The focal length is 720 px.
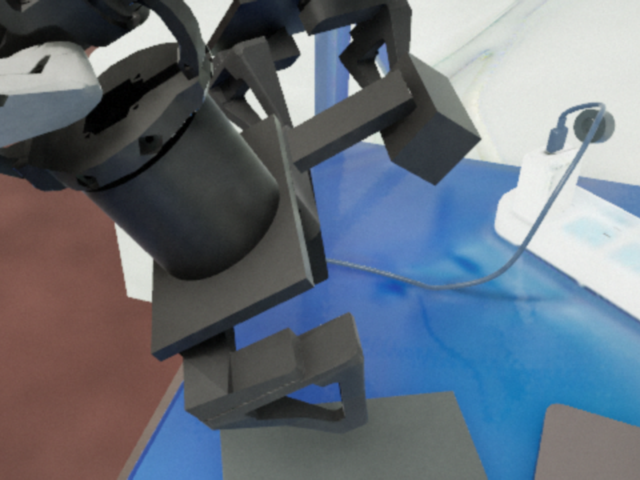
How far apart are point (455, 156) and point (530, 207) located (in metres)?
0.33

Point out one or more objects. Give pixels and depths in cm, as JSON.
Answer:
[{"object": "black cable", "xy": [588, 123], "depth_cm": 49.1}]

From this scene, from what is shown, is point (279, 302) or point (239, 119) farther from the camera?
point (239, 119)

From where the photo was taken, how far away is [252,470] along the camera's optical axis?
0.40 meters

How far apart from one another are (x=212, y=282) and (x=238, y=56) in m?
0.18

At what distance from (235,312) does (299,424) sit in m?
0.08

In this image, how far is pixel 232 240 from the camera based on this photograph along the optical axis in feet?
0.86

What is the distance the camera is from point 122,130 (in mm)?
231

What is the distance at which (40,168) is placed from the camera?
237 mm

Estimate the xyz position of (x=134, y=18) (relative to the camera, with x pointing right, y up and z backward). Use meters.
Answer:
(-0.055, 0.065, -0.210)

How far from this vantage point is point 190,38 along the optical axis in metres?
0.21

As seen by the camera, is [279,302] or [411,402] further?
[411,402]

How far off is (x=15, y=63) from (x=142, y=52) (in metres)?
0.08

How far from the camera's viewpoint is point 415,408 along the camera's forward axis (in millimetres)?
433

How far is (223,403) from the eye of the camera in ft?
0.85

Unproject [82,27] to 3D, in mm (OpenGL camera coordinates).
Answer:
(-66, 59, -196)

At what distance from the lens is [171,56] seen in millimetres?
247

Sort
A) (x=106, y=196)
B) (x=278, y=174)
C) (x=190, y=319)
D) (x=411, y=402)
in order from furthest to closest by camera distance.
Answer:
(x=411, y=402)
(x=278, y=174)
(x=190, y=319)
(x=106, y=196)
